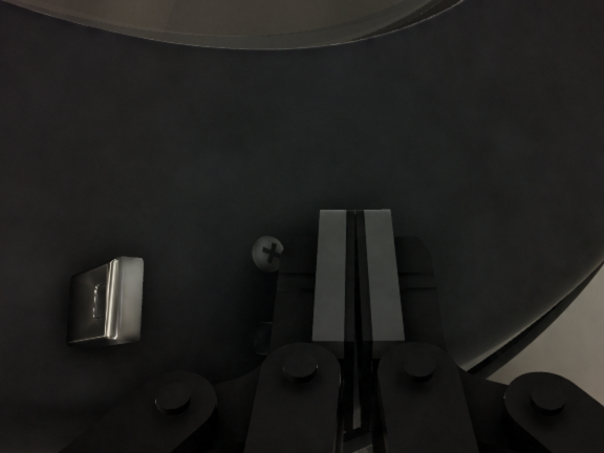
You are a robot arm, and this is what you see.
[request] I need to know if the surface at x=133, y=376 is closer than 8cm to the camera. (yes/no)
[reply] No
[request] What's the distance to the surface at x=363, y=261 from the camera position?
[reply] 14.8cm
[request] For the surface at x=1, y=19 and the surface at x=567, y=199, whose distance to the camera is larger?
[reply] The surface at x=567, y=199
